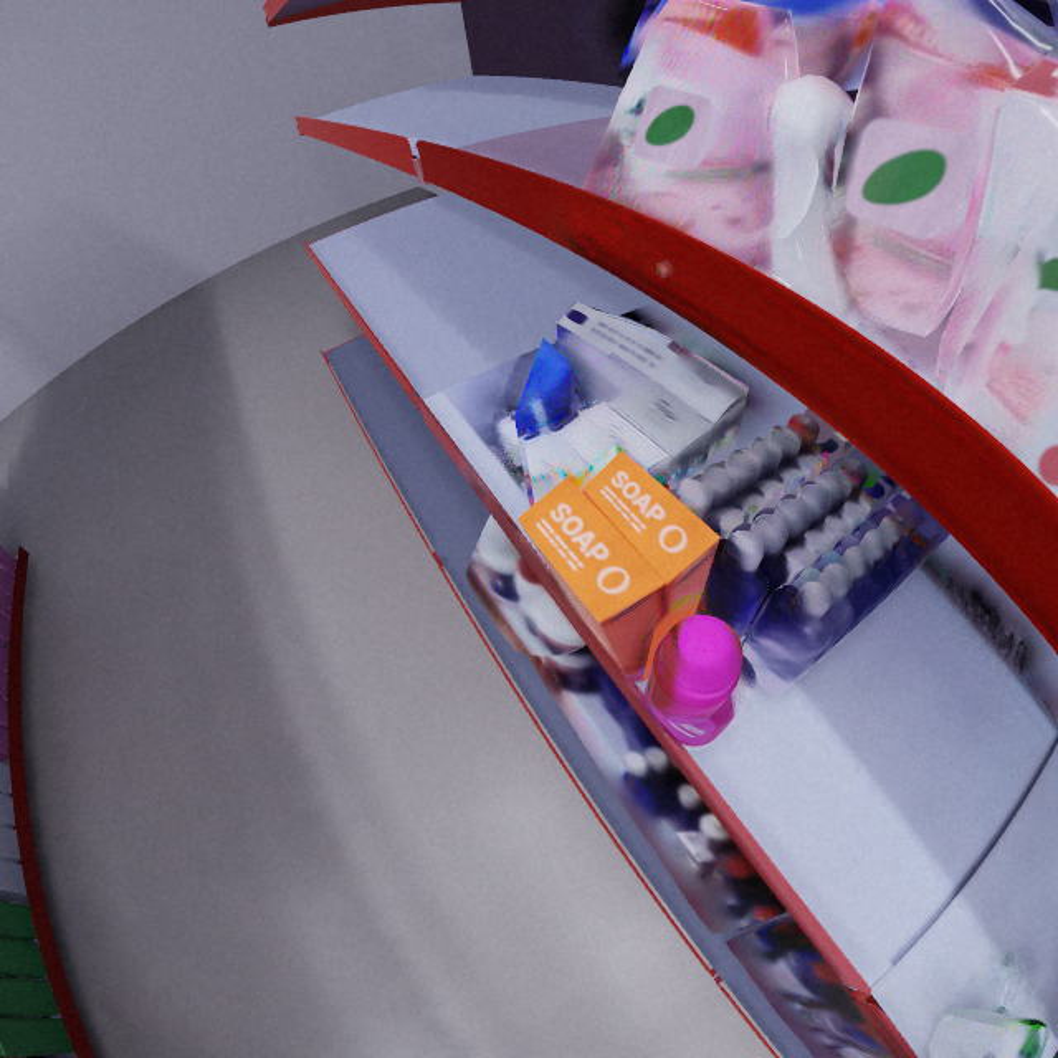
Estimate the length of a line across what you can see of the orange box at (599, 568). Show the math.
Real size ≈ 13.4 cm
Opposite edges: (545, 496), (652, 639)
Size in pixels = √((652 - 545)² + (639 - 496)²) = 179 px
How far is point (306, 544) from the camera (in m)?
1.140
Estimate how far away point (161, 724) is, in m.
0.903
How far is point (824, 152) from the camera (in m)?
0.198
